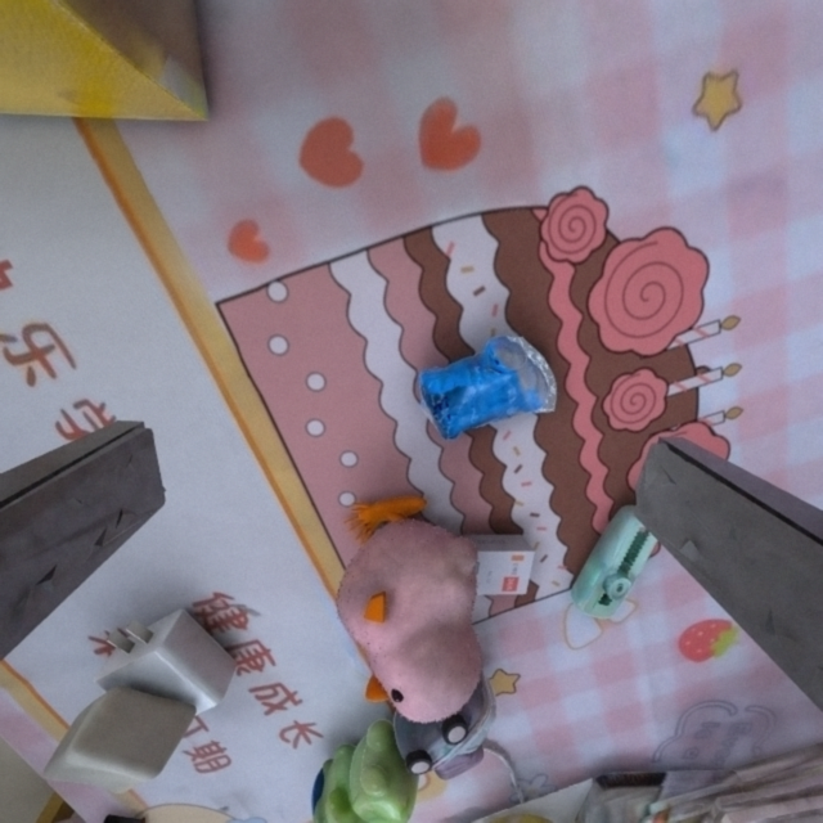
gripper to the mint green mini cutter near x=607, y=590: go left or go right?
Right, I think.
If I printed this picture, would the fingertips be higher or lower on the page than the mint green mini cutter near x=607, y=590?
The fingertips are higher in the picture.
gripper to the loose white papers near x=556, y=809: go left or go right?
Right, I think.
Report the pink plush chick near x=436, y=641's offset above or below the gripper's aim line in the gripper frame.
Shift 0.105 m down.
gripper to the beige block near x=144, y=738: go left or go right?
Left, I think.
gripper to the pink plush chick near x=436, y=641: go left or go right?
Right, I think.
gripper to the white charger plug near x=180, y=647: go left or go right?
Left, I think.
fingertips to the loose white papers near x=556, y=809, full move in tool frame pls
It's 0.112 m right, 0.346 m down and 0.120 m forward in the gripper's frame.
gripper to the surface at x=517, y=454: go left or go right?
Right, I think.
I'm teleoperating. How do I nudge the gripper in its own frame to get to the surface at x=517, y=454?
The TCP reaches the surface at x=517, y=454 after a tool-frame translation of 0.057 m right, 0.053 m down and 0.120 m forward.
